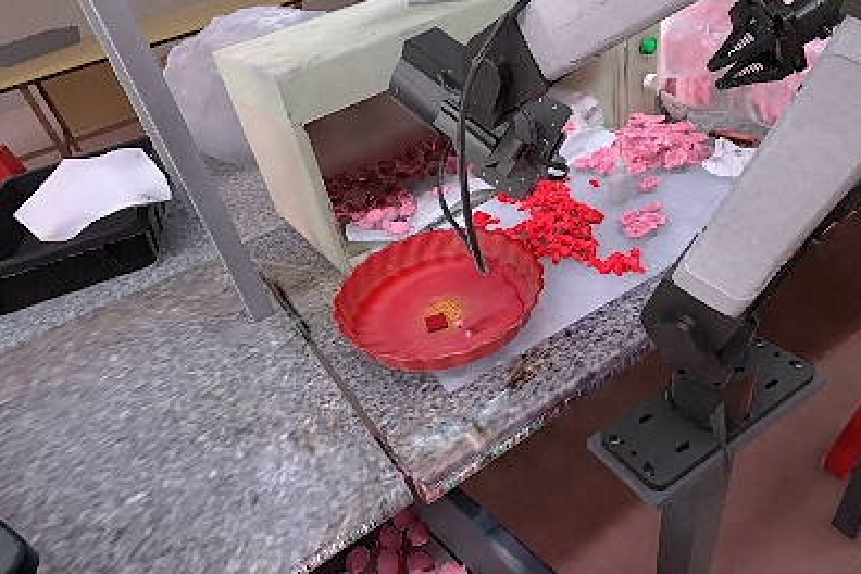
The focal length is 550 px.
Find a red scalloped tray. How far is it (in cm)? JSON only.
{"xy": [446, 272], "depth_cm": 74.1}
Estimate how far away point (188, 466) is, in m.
0.572
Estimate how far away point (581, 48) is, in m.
0.356
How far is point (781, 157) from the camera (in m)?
0.317
